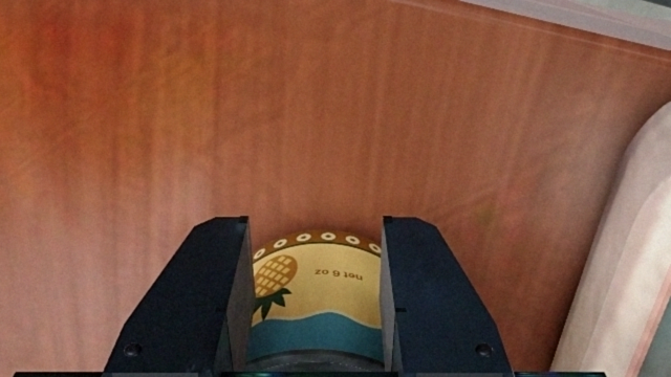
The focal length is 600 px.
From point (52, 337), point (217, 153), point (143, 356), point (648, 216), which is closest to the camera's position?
point (143, 356)

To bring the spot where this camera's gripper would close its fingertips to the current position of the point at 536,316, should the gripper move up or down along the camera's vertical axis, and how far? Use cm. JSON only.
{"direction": "down", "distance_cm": 2.6}

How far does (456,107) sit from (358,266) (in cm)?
5.0

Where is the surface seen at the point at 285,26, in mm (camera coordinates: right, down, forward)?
(-13, -41, 152)

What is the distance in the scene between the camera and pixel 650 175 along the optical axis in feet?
0.474

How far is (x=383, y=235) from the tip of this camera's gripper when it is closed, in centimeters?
1.8

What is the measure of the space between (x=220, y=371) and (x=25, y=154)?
105 mm

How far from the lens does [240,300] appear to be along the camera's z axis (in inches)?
4.66

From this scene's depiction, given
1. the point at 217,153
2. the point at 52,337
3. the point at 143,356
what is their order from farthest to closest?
1. the point at 52,337
2. the point at 217,153
3. the point at 143,356

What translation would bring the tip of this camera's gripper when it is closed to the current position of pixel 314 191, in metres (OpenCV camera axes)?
(-0.002, -0.014, 0.034)

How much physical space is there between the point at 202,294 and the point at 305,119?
0.227ft

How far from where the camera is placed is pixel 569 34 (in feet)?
0.501

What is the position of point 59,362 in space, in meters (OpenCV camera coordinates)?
(-0.092, 0.058, 0.198)

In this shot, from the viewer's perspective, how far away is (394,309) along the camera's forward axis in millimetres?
103

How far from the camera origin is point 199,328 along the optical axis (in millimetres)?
99

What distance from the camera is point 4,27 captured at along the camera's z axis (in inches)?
6.03

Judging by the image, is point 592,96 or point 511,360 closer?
point 592,96

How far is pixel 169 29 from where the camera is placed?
0.153 metres

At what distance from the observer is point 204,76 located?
15.8 cm

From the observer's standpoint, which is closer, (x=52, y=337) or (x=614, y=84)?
(x=614, y=84)

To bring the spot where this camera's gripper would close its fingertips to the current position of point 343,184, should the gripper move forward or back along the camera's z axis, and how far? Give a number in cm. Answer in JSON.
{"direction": "forward", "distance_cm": 3.3}

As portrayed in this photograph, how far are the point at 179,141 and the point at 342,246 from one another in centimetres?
5.4

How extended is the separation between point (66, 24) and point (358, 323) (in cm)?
10.5

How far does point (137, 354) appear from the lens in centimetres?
9.4

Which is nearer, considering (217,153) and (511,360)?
(217,153)

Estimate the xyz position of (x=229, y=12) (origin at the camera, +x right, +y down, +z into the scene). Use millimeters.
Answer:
(-27, -45, 151)

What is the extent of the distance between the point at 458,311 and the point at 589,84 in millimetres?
86
